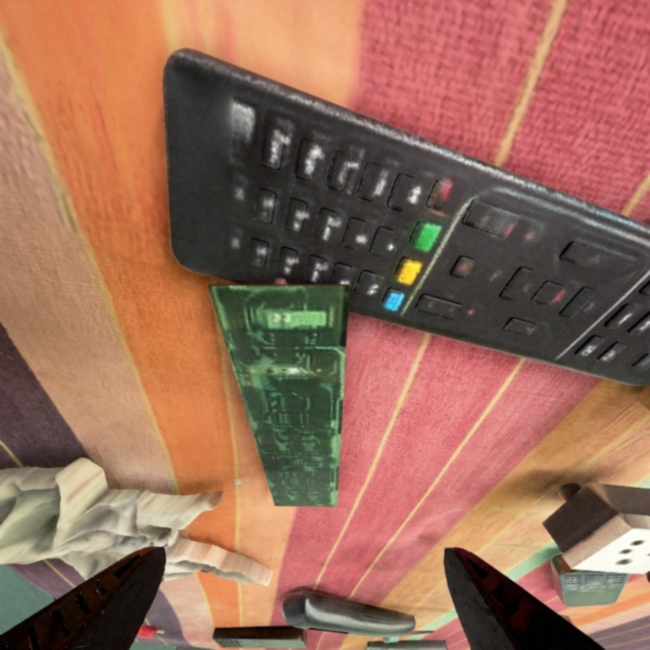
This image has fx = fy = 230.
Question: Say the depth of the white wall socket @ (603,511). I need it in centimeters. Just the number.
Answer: 11.6

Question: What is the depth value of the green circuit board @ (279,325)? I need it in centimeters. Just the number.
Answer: 7.3

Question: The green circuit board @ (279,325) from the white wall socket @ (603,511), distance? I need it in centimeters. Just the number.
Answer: 18.6

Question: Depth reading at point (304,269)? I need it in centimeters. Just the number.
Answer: 6.6

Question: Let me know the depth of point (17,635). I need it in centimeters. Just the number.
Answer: 4.2

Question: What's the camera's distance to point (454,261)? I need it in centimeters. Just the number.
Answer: 6.5

